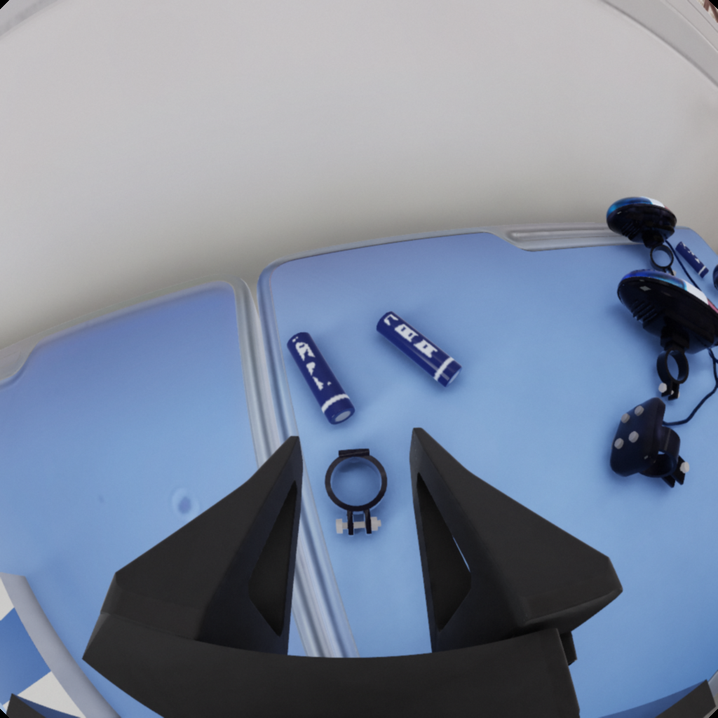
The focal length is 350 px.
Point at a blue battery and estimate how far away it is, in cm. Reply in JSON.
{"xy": [396, 335], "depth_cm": 17.7}
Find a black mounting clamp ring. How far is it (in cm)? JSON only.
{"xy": [672, 388], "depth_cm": 16.6}
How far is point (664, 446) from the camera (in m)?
0.12
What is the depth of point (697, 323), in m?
0.16
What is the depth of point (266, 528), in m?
0.07
